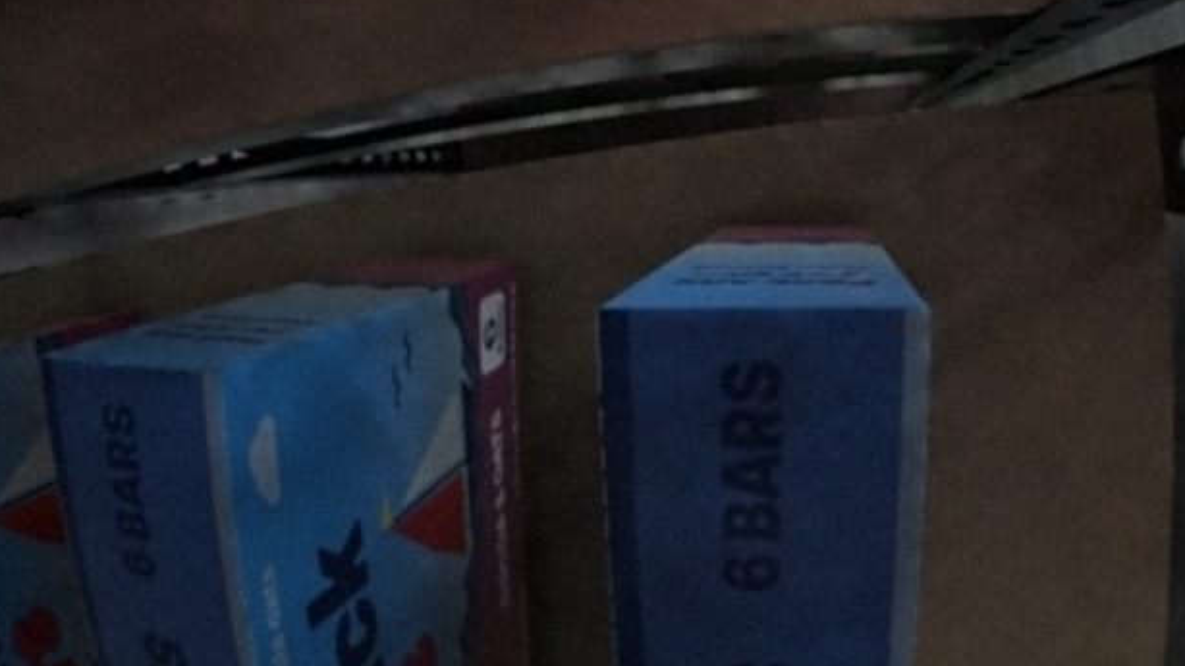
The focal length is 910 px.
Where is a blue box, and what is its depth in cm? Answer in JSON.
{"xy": [801, 369], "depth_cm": 10.1}
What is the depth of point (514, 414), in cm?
24.3
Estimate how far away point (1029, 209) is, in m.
0.227
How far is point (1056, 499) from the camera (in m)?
0.241
